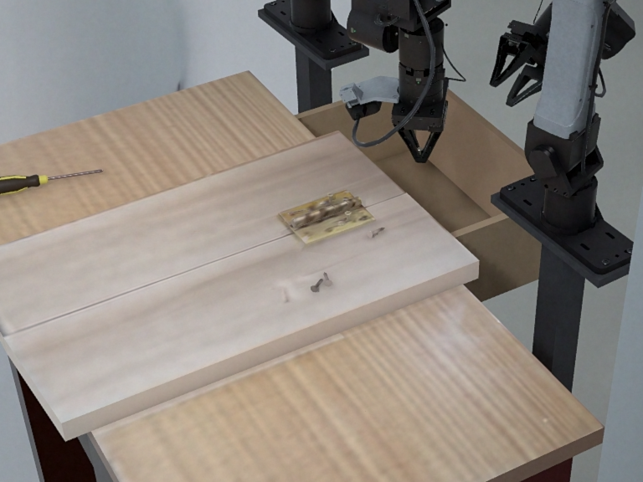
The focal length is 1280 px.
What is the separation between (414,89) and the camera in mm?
1631

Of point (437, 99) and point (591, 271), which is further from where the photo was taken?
point (437, 99)

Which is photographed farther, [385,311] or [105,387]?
[385,311]

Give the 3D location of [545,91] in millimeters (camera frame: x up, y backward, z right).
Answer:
(174, -1495, 261)

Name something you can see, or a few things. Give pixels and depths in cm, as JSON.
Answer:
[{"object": "wooden board", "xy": [242, 209], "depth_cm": 165.6}, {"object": "brass hinge", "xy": [330, 216], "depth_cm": 163.2}]

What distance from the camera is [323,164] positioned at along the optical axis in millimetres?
1730

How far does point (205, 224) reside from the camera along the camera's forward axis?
1.633 m

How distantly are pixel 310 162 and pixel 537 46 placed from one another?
1.378 ft

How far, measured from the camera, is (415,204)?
165.1 centimetres

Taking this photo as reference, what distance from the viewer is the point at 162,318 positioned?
4.898 ft

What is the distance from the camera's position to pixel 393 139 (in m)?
2.079

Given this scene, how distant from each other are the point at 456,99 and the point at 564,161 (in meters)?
0.454

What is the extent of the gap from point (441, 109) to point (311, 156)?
0.673 ft

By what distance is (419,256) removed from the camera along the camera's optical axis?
1567 millimetres

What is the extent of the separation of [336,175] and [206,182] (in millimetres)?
174

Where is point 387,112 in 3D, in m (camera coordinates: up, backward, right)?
(0.204, -2.041, 0.105)

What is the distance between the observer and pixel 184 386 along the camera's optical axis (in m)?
1.426

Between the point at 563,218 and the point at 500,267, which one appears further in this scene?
the point at 500,267
